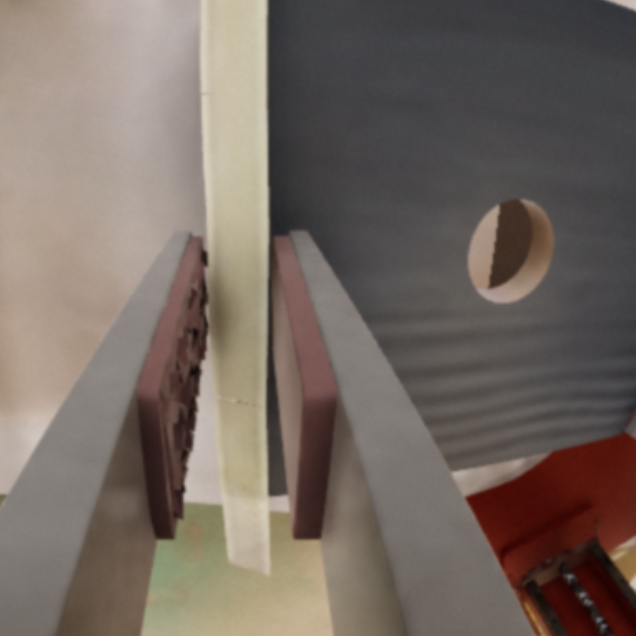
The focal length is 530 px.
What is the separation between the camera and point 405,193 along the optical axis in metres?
0.11

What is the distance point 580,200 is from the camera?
12.4 cm

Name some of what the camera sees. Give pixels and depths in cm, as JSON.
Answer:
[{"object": "long cream strip", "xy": [230, 115], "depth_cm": 7.6}]

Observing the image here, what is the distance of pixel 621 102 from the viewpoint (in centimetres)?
11.6

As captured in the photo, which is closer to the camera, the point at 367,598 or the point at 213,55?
the point at 367,598

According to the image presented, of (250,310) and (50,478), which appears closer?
(50,478)

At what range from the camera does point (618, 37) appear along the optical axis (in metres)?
0.11

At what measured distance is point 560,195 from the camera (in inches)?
4.79

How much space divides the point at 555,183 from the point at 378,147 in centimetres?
4.8

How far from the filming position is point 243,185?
0.08 m

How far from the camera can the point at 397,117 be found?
104 mm

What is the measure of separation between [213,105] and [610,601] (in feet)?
2.83

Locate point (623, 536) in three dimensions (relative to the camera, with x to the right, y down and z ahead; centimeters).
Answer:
(58.5, 40.1, 82.8)

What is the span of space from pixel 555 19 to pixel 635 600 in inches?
31.31

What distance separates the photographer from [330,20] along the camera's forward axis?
0.09 metres

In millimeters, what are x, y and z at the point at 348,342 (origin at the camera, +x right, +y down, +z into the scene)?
(3, 2, 54)

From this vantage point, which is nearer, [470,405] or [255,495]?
[255,495]

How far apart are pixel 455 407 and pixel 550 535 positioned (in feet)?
2.41
